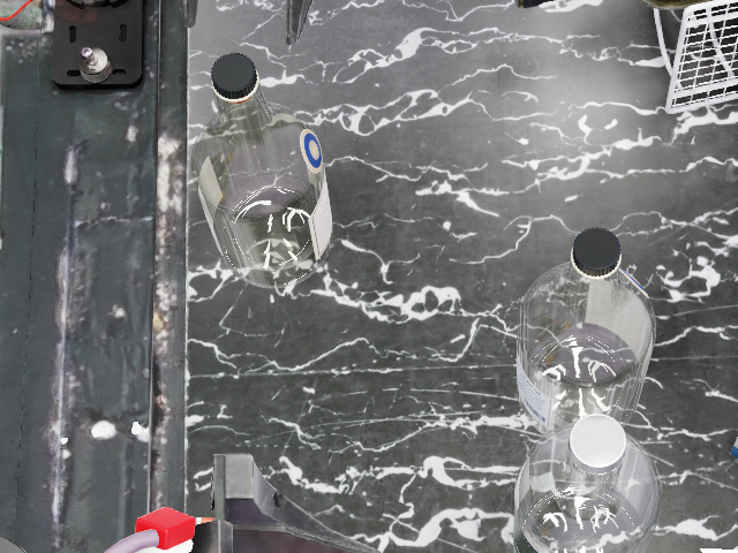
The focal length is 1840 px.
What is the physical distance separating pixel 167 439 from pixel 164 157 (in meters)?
0.232

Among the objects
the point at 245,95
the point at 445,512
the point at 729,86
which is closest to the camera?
the point at 245,95

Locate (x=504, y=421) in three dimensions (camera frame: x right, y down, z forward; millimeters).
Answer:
(97, 104, 1318)

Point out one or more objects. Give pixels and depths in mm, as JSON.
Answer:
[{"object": "clear bottle", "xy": [277, 218], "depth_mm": 1250}, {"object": "white wire wine rack", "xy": [684, 24], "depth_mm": 1285}]

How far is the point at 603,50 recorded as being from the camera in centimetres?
143.0

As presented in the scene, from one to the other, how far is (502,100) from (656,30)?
0.135 m

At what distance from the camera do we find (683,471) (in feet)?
4.252

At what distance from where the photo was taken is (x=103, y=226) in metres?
1.398

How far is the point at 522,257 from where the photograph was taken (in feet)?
4.484

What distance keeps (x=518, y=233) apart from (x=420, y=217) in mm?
75

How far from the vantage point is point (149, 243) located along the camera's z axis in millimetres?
1390

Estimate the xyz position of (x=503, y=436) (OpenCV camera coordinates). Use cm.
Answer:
(9.6, 11.4, 131.4)

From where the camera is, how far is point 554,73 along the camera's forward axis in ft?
4.675

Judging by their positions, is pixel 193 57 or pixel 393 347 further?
pixel 193 57

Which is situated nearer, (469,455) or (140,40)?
(469,455)

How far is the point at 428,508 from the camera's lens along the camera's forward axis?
129.7 centimetres

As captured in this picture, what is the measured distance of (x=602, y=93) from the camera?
4.644 ft

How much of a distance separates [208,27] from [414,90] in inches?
6.88
